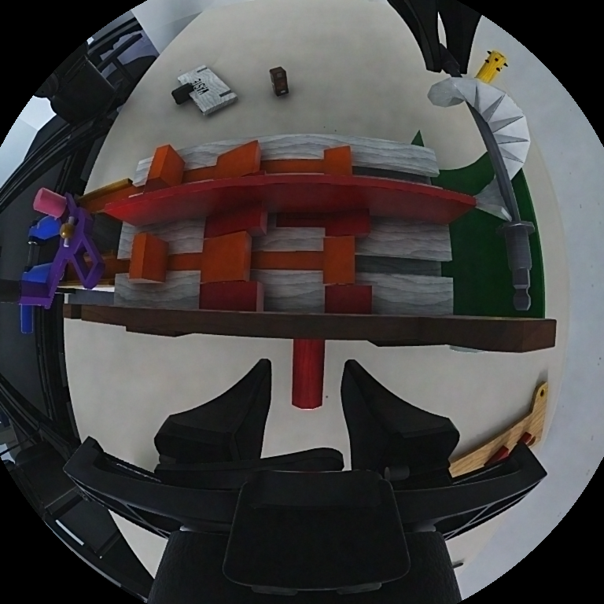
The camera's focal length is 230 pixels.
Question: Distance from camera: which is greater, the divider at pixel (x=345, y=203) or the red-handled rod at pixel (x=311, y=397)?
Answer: The red-handled rod

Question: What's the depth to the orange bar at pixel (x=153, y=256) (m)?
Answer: 0.089 m

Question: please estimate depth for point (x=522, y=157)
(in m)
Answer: 0.069 m

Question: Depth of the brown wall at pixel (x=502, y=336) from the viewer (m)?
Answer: 0.037 m

